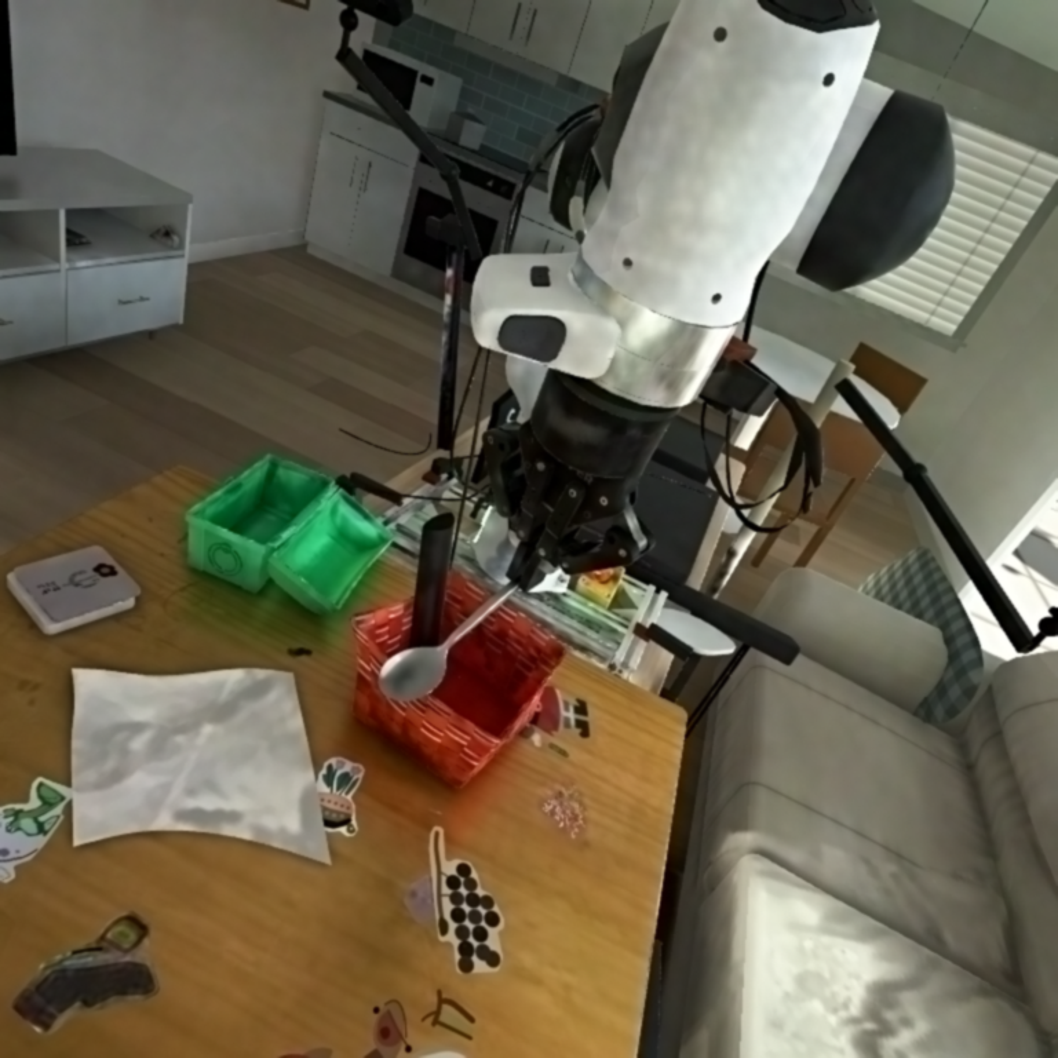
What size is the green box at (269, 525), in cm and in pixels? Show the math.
True size: about 16.3 cm
Endpoints: (205, 498), (368, 567)
Size in pixels = sqrt((368 - 205)^2 + (567 - 498)^2) = 177 px
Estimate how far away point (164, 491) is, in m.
0.74
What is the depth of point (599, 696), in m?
0.71
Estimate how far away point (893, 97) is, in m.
0.35
